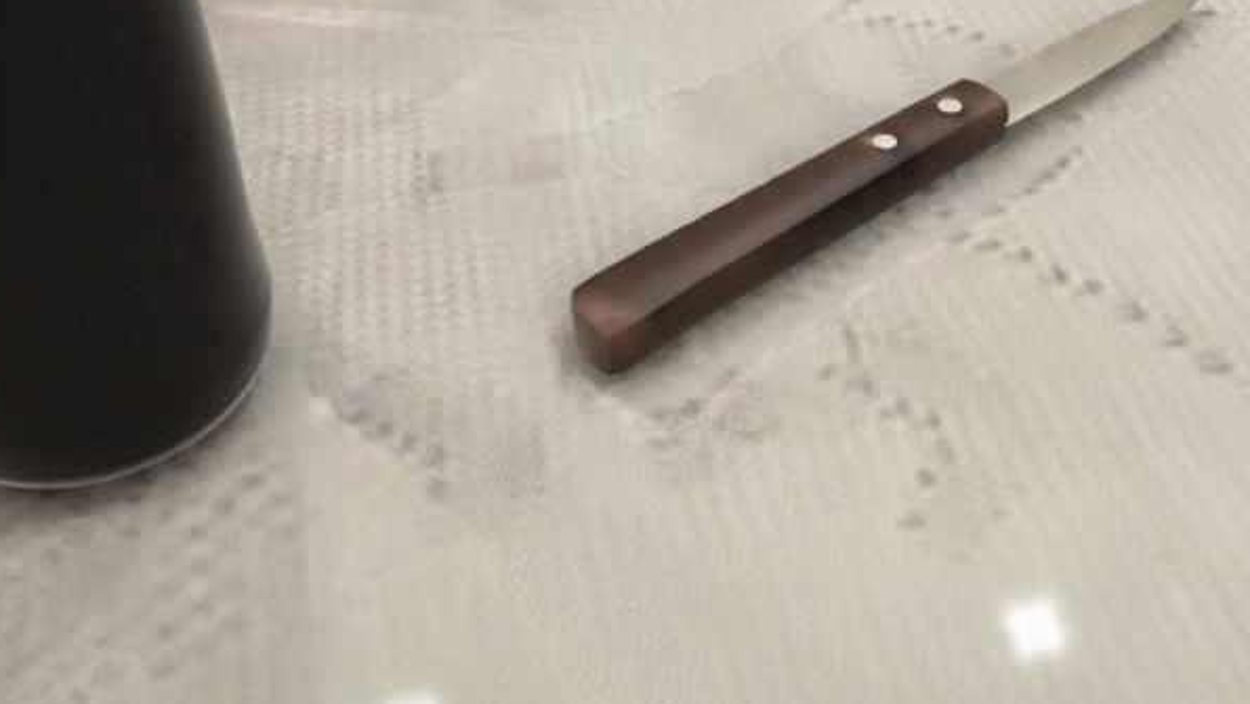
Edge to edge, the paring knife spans 1.6cm.
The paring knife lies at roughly 28.5cm from the camera.
